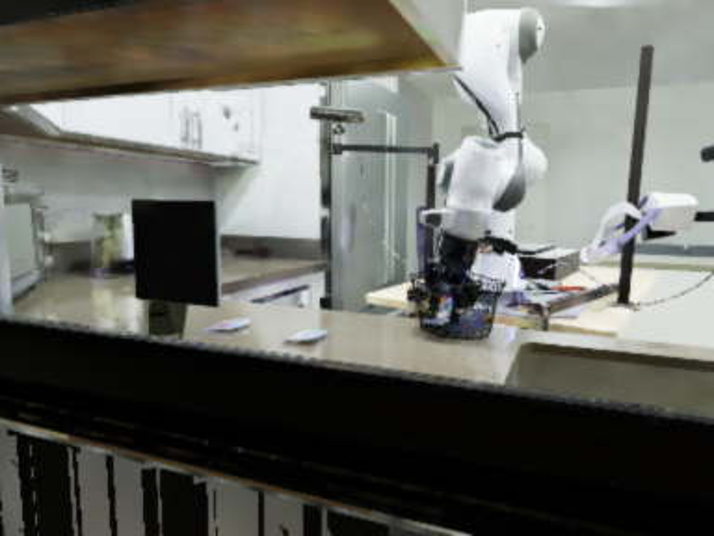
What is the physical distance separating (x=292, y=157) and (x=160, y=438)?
1798mm

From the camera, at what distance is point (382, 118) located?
2.503m

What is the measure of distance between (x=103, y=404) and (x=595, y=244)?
1.293 m

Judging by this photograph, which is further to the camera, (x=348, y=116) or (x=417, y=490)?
(x=348, y=116)

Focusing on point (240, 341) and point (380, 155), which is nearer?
point (240, 341)

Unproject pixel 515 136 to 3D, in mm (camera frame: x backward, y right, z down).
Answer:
(-973, 328, -270)

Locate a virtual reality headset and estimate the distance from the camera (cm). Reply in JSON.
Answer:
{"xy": [662, 218], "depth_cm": 116.5}

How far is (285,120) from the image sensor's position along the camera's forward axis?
2.218 meters

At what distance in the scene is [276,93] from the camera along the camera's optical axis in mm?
2227

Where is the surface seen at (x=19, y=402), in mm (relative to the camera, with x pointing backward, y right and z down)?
(-639, -411, 166)

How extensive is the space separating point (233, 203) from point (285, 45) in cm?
185.2

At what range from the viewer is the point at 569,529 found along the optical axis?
0.370m

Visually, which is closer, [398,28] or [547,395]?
[547,395]

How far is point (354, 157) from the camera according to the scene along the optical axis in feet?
7.337

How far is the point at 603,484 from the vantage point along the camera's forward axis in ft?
1.168

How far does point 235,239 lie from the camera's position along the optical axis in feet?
7.834

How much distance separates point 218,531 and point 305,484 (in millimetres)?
140

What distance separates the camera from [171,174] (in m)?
2.210
